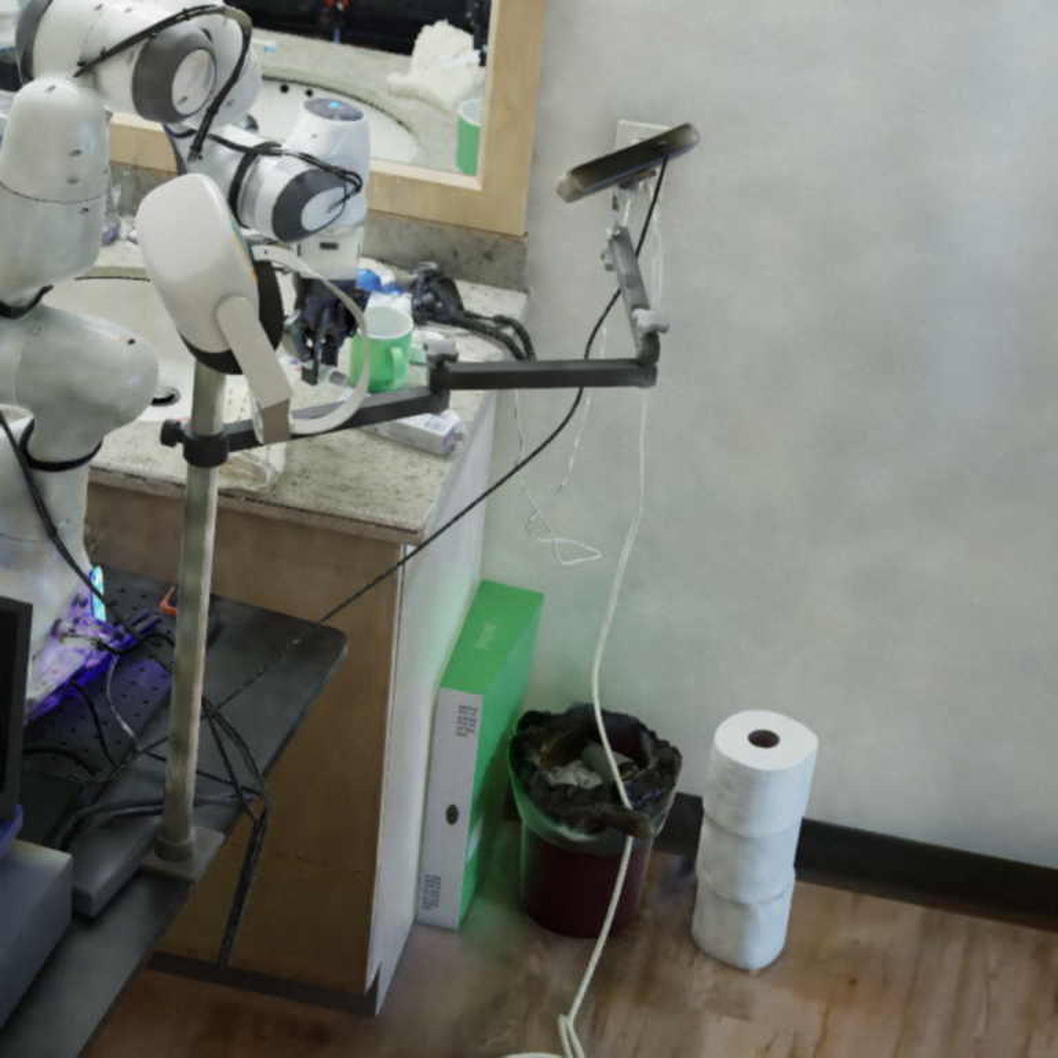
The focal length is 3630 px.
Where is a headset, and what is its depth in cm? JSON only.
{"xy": [172, 229], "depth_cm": 328.3}
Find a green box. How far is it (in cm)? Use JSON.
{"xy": [492, 639], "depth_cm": 473.6}
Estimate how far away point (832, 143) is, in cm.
442.0
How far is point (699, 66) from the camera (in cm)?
440.2
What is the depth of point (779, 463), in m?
4.687
